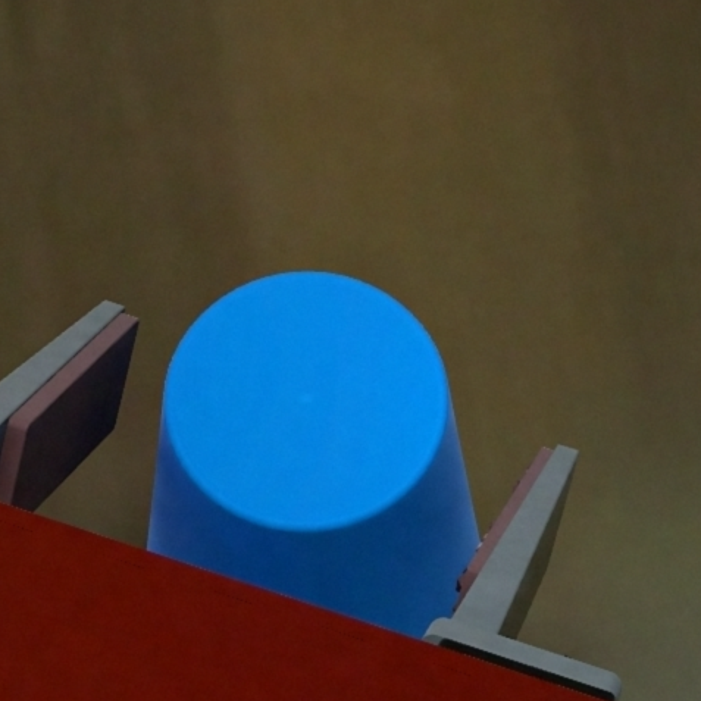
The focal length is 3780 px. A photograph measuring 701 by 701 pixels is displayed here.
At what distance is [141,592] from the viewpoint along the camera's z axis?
1.526 feet

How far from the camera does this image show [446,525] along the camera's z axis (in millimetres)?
579

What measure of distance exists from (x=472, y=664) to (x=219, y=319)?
0.370 ft

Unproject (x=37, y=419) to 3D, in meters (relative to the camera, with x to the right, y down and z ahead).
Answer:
(-0.045, 0.010, 0.540)

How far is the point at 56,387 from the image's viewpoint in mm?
551

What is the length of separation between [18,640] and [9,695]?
0.048 ft

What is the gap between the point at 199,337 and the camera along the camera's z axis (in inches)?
22.26

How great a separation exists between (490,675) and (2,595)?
0.201 feet

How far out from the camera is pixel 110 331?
1.893ft

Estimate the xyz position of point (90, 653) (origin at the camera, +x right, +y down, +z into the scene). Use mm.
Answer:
(-31, 36, 446)

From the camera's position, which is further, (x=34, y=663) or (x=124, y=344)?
(x=124, y=344)

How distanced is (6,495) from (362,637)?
8.9 centimetres

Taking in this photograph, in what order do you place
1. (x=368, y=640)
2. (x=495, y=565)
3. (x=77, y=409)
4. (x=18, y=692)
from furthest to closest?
(x=77, y=409) > (x=495, y=565) > (x=368, y=640) > (x=18, y=692)

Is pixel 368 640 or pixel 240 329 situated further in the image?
pixel 240 329

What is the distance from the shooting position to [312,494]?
0.56 m

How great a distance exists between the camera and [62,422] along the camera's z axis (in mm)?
556

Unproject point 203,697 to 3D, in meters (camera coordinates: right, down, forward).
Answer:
(-0.017, 0.041, 0.443)

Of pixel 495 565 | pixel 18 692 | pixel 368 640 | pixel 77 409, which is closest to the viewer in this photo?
pixel 18 692

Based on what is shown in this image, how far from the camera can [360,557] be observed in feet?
1.85

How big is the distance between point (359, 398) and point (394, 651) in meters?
0.10

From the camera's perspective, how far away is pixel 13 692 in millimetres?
432

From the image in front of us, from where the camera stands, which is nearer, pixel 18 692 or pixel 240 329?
pixel 18 692

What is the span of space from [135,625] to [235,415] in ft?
0.35
